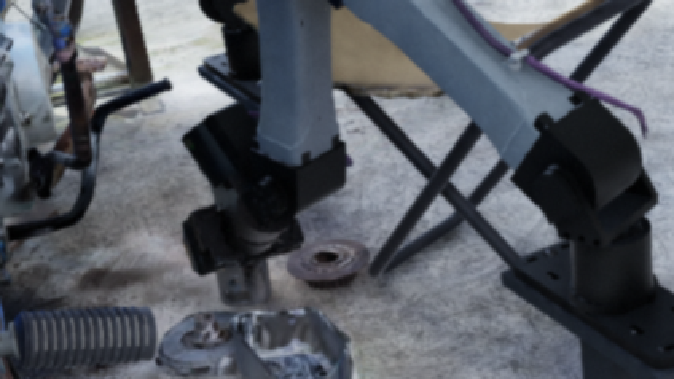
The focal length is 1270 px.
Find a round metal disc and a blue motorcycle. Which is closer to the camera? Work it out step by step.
Round metal disc: pixel (322, 268), depth ≈ 139.5 cm
Blue motorcycle: pixel (15, 85), depth ≈ 112.6 cm
Comparison: 112.6 < 139.5
Answer: blue motorcycle
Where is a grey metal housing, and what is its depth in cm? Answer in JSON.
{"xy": [321, 359], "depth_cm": 127.0}
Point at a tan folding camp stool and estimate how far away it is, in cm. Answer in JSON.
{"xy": [383, 62], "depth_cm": 123.9}
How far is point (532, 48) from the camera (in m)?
1.08
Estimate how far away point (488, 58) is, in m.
0.95
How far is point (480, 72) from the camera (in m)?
0.95
